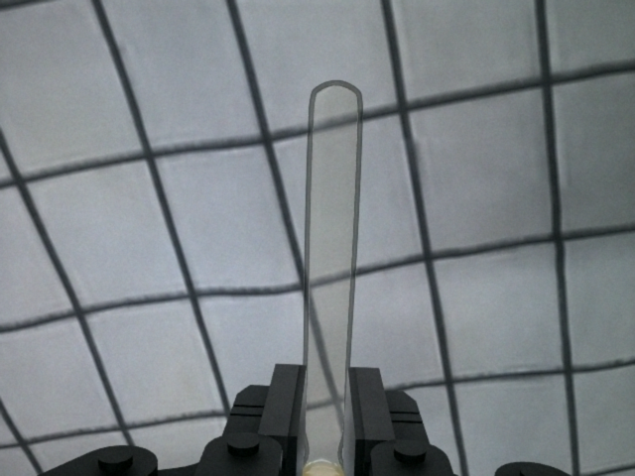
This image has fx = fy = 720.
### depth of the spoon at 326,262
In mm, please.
141 millimetres from the camera.

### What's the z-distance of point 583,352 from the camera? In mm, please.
Estimated at 225 millimetres.

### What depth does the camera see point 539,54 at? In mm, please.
Around 186 millimetres.

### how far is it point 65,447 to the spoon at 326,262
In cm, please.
The distance is about 16.4 centimetres.

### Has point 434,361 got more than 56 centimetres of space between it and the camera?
No.

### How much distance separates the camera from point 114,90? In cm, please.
About 19.8 centimetres.

